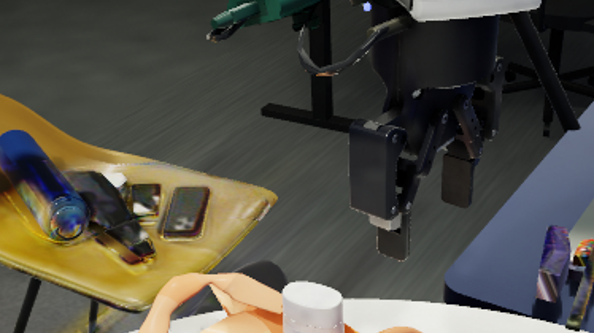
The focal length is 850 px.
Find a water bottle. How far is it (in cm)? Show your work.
Pixel: (18, 165)
Edge pixels: (21, 198), (60, 172)
Size in pixels = sqrt((60 - 21)**2 + (198 - 172)**2) = 47 px
Actual size ~ 8.5 cm
Depth = focal length * actual size / size in pixels = 850 * 8.5 / 47 = 153.7 cm
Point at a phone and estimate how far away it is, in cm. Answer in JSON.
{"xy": [186, 213], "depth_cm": 157.0}
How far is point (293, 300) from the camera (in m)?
0.635
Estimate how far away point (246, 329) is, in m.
0.750
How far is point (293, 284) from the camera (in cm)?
65.2
